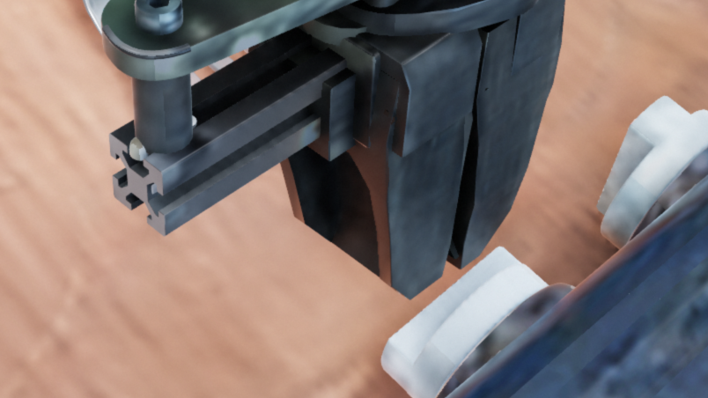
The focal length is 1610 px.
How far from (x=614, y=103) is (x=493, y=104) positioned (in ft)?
0.310

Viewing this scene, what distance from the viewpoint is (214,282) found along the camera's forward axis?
0.927ft

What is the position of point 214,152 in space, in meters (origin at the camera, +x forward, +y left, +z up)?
(0.196, 0.017, 0.006)

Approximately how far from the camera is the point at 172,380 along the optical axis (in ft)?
0.890

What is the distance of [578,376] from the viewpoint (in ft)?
0.758

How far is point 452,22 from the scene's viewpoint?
0.672 feet

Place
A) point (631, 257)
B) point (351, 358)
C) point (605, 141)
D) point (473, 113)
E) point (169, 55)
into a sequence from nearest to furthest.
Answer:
1. point (169, 55)
2. point (473, 113)
3. point (631, 257)
4. point (351, 358)
5. point (605, 141)

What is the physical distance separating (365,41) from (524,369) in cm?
5.7

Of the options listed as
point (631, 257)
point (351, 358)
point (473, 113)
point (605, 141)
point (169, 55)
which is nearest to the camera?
point (169, 55)

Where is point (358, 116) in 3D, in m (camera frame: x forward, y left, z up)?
(0.211, -0.001, 0.011)

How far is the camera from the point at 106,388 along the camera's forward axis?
0.269 m

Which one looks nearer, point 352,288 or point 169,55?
point 169,55

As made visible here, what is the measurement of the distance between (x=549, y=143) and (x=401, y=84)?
10.8cm

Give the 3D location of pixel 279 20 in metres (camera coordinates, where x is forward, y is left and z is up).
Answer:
(0.187, 0.009, 0.021)

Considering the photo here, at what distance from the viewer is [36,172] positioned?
0.291 metres

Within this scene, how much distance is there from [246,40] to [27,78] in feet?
0.418

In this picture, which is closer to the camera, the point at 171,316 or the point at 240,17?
the point at 240,17

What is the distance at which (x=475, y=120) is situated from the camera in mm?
223

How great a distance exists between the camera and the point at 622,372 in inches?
9.15

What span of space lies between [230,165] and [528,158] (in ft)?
0.186

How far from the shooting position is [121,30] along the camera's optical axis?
0.595 feet

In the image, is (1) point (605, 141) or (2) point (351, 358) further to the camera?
(1) point (605, 141)

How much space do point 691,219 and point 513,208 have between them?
0.054 metres
